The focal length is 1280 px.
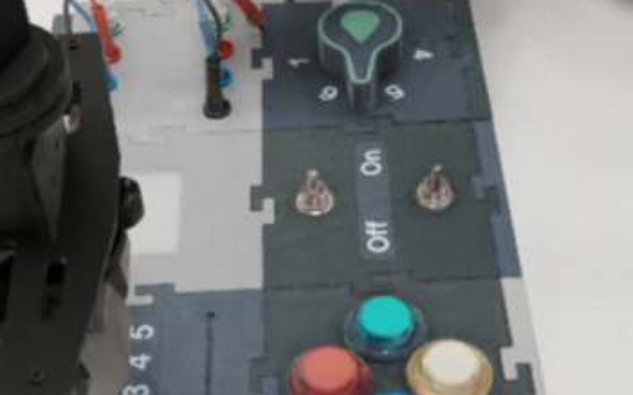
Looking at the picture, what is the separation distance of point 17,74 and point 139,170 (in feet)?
0.871

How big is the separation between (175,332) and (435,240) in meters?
0.119

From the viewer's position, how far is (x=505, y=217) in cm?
56.4

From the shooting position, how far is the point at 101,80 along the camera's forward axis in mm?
404

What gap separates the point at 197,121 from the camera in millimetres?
616

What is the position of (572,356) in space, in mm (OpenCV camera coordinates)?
(124, 77, 615)

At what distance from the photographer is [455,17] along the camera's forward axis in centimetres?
66.6

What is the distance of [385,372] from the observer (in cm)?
50.6

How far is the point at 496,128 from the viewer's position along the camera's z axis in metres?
0.732

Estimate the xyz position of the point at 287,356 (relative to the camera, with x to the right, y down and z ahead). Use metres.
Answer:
(-0.012, 0.064, 0.514)

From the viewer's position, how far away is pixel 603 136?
2.375ft

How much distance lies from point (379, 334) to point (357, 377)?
1.9 cm

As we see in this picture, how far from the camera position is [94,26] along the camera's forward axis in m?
0.607

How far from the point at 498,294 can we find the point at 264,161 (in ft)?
0.431

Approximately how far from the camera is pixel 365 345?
0.511 meters

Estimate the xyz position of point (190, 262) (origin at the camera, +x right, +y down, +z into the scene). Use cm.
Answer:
(-5.4, 2.8, 55.2)
